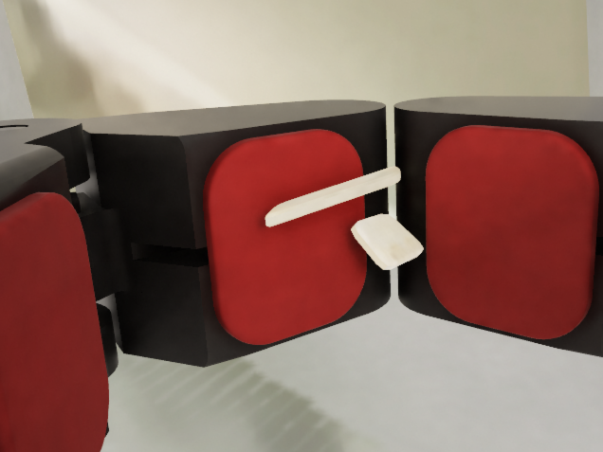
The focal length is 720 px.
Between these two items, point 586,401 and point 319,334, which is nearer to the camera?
point 586,401

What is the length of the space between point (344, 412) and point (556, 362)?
0.258 ft

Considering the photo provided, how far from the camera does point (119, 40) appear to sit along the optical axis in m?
0.298

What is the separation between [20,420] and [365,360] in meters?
0.200

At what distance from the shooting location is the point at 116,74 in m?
0.302

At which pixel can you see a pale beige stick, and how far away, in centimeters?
(307,207), 11.5 centimeters

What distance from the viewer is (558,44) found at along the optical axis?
0.308 metres

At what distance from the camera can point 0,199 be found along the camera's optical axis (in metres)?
0.076

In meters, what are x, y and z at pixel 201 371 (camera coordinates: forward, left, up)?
(0.268, 0.036, -0.054)

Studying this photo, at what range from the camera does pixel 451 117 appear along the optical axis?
0.391 feet

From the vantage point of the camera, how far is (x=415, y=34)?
0.304 meters

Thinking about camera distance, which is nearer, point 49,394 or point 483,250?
point 49,394

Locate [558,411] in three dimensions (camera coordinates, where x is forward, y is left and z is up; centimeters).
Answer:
(22.4, -8.3, -6.0)

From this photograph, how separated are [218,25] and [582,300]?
0.225 m

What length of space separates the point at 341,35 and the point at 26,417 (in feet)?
0.829

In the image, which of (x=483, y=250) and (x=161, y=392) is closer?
(x=483, y=250)

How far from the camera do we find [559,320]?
0.112 meters

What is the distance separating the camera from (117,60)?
30.0 cm
